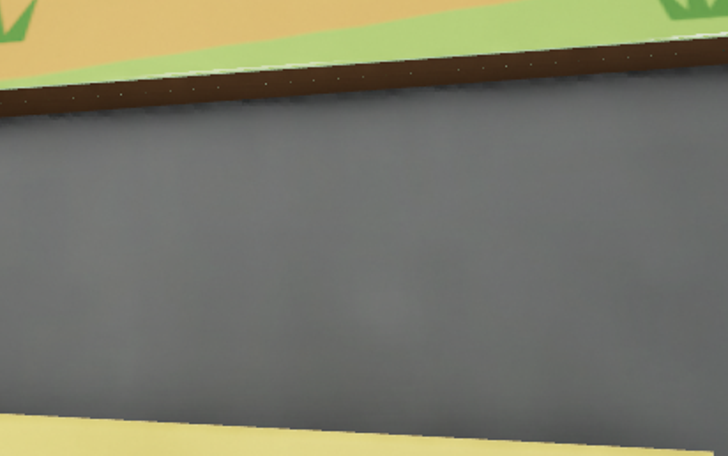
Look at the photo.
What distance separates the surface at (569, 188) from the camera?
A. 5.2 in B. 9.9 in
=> A
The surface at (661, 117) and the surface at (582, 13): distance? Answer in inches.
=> 0.5 in
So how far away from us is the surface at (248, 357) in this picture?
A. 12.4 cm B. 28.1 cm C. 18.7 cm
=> A
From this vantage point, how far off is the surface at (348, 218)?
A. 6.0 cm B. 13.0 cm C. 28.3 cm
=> B
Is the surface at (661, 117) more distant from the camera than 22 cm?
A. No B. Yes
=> A
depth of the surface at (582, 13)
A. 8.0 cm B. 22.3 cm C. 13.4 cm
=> C
